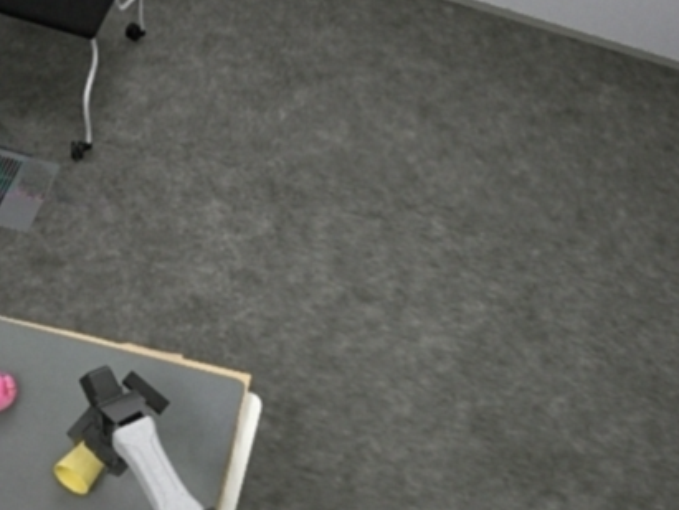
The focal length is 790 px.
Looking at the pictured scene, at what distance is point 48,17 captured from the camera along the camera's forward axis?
2584mm

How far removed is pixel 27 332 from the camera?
159.8cm

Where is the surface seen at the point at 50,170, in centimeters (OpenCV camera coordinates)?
(-105.1, -30.6, 280.7)

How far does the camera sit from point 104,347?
1.626 m

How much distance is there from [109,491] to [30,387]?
0.890ft

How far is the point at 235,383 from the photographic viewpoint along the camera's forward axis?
165.8cm

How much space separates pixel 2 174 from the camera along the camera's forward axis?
2.743 m

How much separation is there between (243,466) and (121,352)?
351 millimetres

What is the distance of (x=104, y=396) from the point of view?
4.124 feet

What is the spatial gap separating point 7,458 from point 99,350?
0.287 m

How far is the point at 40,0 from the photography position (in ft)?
8.575

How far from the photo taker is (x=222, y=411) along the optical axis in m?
1.612

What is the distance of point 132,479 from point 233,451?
22.4cm

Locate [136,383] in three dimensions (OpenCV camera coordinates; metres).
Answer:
(-0.363, 0.230, 1.373)

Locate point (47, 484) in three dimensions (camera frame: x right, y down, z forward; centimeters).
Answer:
(-55.2, 43.2, 143.0)

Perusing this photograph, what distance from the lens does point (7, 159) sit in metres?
2.790
